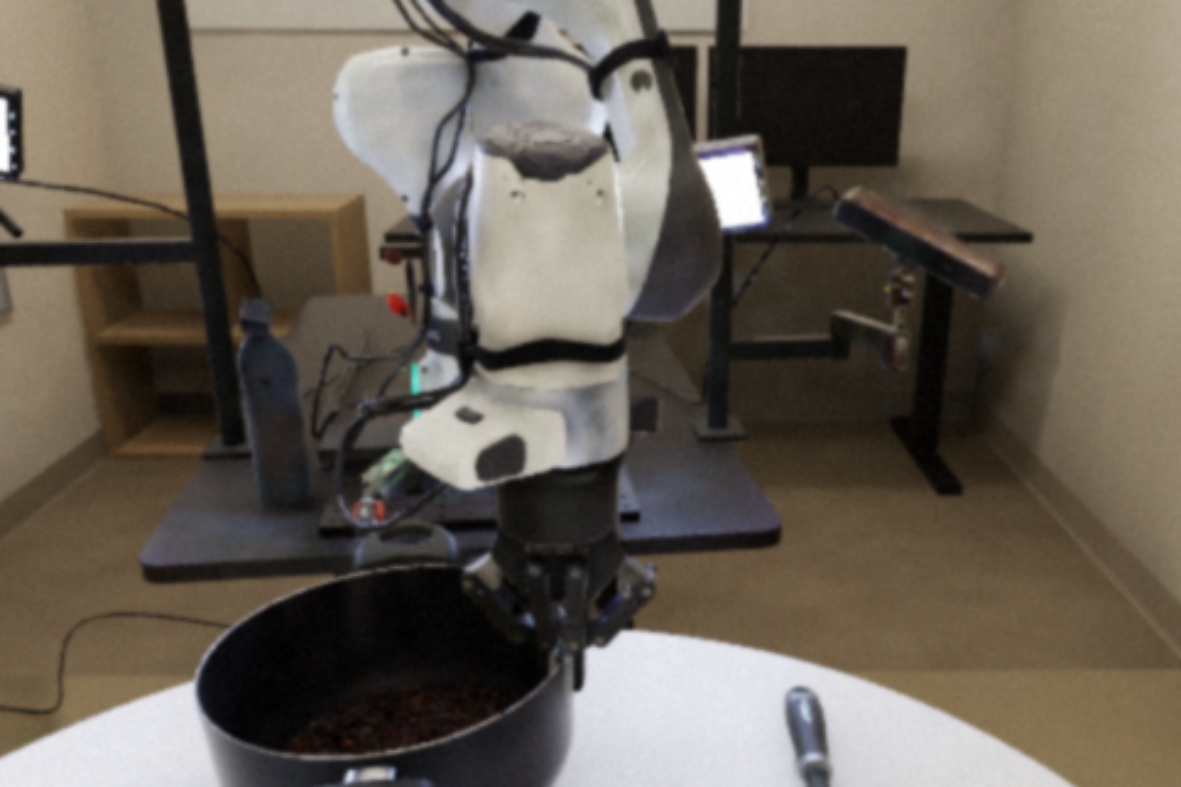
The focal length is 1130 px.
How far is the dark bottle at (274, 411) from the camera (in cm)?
111.4
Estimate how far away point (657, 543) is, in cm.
107.0
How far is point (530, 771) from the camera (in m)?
0.70
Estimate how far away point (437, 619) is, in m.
0.88
